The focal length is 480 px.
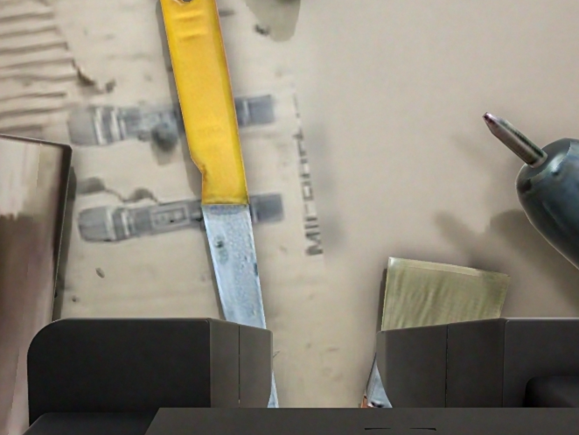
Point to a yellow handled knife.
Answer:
[184, 41]

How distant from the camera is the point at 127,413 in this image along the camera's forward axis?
0.251ft

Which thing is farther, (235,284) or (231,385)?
(235,284)

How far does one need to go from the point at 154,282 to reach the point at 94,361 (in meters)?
0.156

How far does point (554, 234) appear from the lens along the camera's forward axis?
18.4cm

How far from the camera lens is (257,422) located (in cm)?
4.7

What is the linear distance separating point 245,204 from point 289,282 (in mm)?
43

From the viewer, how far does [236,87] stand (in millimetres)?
217

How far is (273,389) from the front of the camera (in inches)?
8.93

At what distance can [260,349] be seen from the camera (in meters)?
0.117

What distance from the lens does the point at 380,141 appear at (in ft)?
0.722

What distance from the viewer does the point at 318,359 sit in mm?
233

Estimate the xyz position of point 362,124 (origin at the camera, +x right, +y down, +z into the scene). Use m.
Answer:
(0.034, -0.043, 0.219)

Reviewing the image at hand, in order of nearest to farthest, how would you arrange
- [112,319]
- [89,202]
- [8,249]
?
1. [112,319]
2. [8,249]
3. [89,202]

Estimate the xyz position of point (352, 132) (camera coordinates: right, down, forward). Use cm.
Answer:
(2.9, -3.9, 22.0)

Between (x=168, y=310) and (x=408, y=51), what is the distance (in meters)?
0.164

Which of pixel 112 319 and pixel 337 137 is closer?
pixel 112 319
